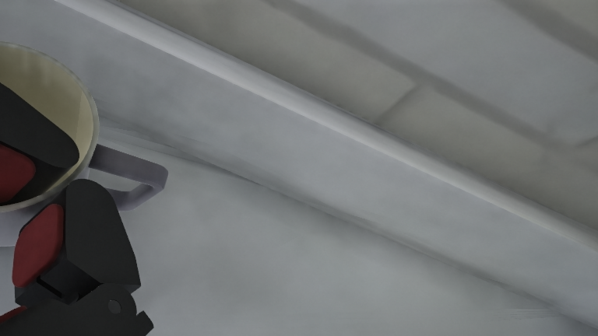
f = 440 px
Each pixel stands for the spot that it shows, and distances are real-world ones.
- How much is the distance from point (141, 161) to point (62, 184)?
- 1.7 inches
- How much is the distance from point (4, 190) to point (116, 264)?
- 2.4 inches
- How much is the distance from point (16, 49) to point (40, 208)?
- 3.3 inches
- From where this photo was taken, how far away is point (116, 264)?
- 7.6 inches
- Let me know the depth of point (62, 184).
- 8.2 inches
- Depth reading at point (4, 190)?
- 7.8 inches
